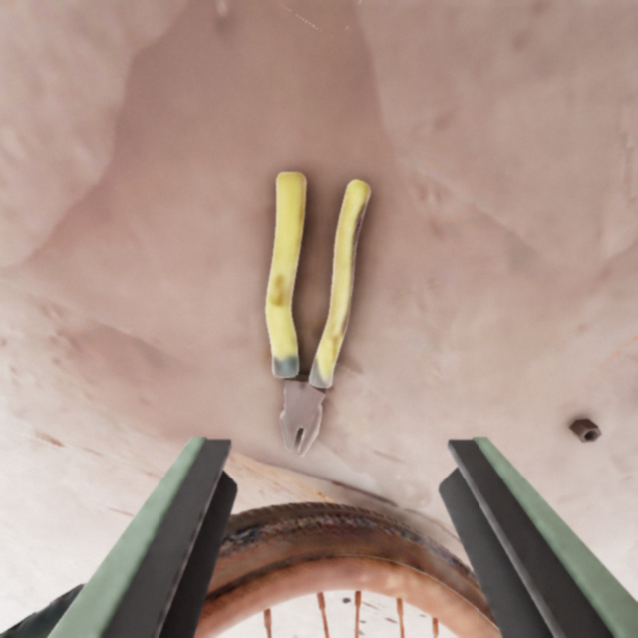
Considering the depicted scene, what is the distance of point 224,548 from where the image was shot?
0.16 m

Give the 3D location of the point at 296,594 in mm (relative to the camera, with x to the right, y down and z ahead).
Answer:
(-14, 177, 175)

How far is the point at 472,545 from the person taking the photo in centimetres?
7.0

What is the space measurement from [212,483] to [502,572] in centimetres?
7.0

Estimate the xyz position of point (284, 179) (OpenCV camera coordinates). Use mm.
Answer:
(-17, -71, 138)

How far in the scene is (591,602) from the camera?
4.6 cm

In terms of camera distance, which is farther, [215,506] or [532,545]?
[215,506]

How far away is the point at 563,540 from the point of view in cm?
5.5

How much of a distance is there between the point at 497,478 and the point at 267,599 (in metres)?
0.17

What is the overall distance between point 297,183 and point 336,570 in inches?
9.75

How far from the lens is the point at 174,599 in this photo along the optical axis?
0.06 metres

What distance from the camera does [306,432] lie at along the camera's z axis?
0.20 metres

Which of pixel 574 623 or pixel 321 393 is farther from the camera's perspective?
pixel 321 393

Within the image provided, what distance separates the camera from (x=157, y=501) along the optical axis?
0.06 metres

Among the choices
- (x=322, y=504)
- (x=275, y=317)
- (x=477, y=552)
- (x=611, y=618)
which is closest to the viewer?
(x=611, y=618)

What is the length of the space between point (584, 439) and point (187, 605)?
0.28m

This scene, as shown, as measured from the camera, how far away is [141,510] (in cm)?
6.0
